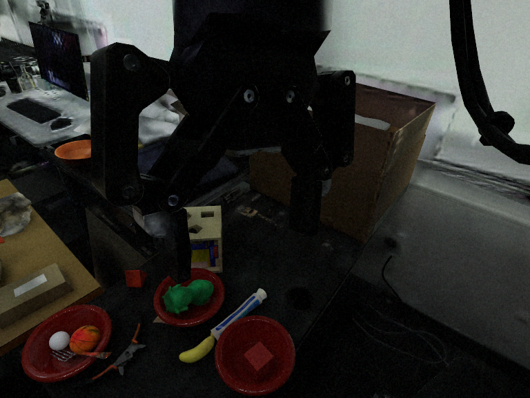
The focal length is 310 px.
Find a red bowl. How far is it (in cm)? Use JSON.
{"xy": [283, 353], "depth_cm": 70.7}
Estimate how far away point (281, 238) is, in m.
1.053
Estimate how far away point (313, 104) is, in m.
0.203
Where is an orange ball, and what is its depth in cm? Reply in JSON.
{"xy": [88, 333], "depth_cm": 69.9}
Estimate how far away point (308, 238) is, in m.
1.057
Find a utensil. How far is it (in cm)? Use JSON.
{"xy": [105, 354], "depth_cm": 64.0}
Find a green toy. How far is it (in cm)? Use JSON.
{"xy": [190, 293], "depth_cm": 77.8}
